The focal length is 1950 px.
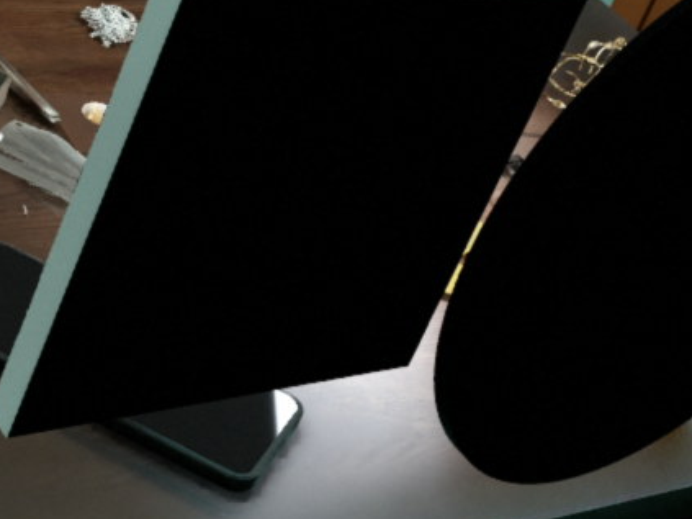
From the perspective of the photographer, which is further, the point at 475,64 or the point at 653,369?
the point at 653,369

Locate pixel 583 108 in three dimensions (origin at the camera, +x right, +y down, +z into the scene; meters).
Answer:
(0.081, -0.051, 0.662)

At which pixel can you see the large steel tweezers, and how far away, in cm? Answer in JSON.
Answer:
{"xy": [26, 92], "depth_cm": 103.0}

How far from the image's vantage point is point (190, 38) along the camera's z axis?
0.528 meters

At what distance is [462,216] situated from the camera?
0.659 metres

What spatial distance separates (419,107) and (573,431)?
0.244 metres

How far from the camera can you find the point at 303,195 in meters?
0.600

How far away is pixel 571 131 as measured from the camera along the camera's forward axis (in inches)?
26.08

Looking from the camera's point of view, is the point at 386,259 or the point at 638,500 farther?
the point at 638,500

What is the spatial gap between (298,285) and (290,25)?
109mm

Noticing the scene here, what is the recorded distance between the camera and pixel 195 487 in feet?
2.715

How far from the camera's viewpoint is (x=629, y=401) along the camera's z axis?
2.698ft

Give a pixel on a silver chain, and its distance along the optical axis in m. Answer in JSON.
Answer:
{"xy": [112, 18], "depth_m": 1.138}

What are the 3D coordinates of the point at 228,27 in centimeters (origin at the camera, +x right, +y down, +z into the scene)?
(-3.2, -6.4, 53.4)

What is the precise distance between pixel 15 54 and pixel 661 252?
0.454 meters

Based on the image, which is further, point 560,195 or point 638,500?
point 638,500

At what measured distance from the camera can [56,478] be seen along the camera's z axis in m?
0.800

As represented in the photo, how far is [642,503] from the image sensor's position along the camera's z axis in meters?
0.945
